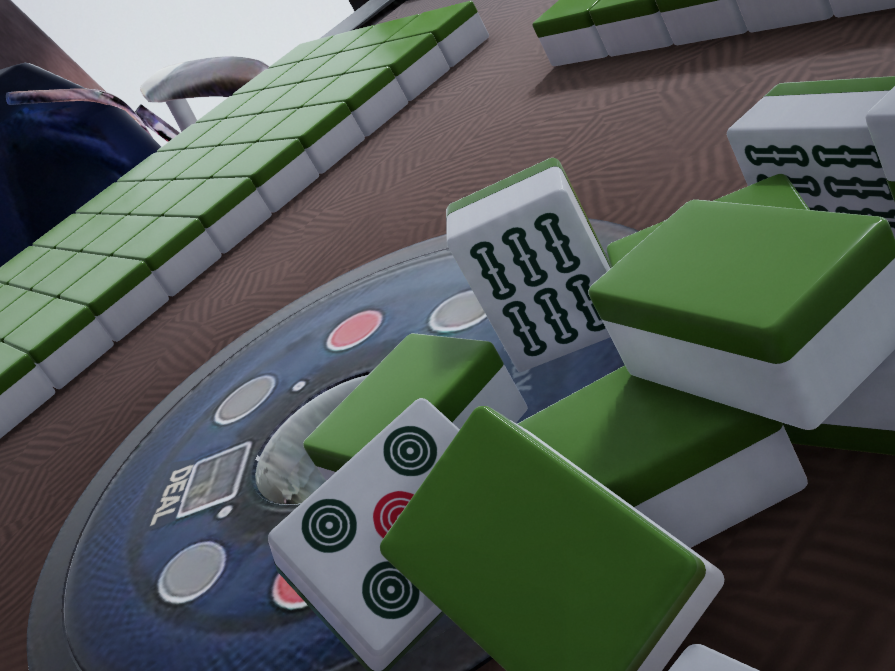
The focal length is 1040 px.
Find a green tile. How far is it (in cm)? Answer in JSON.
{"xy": [738, 321], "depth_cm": 19.1}
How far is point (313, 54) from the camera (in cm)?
72.7
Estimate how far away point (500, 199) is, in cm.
29.3
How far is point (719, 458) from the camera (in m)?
0.211
